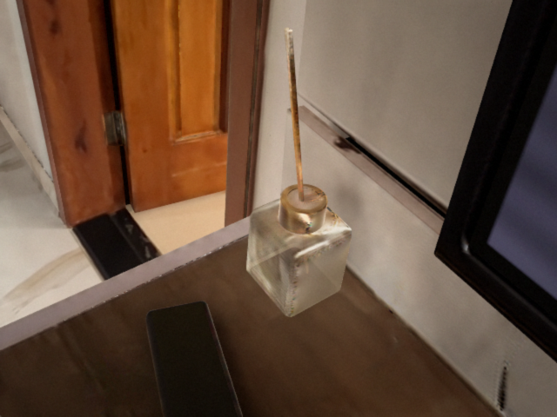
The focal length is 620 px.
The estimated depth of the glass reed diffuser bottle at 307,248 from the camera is 40.0 cm.
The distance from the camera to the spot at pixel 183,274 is 46.0 cm.
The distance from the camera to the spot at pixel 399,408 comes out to 39.1 cm.
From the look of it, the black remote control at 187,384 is 37.3 cm from the camera.
